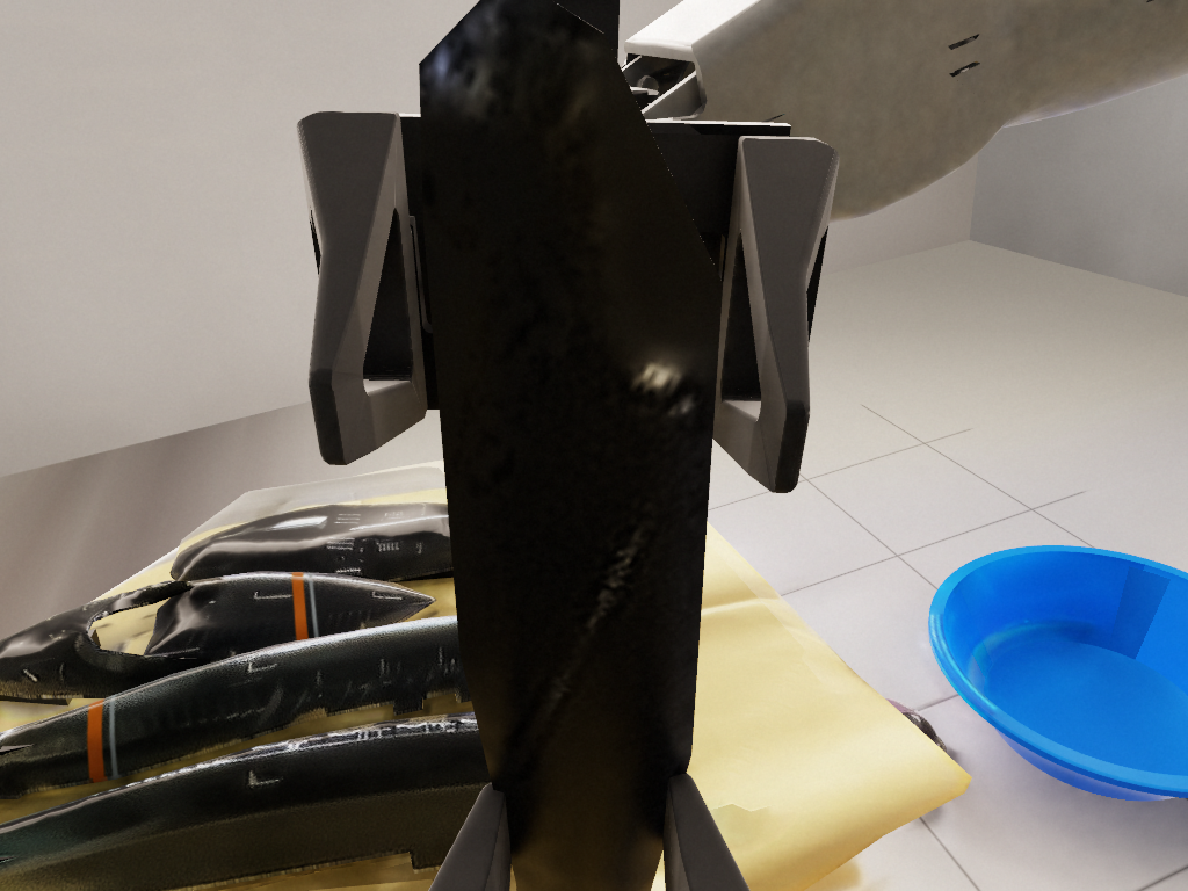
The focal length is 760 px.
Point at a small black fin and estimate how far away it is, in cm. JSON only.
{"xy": [543, 367], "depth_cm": 7.1}
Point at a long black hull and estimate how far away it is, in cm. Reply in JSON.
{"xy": [133, 737], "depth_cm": 38.5}
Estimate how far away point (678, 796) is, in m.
0.100
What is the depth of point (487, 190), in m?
0.064
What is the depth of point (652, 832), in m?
0.110
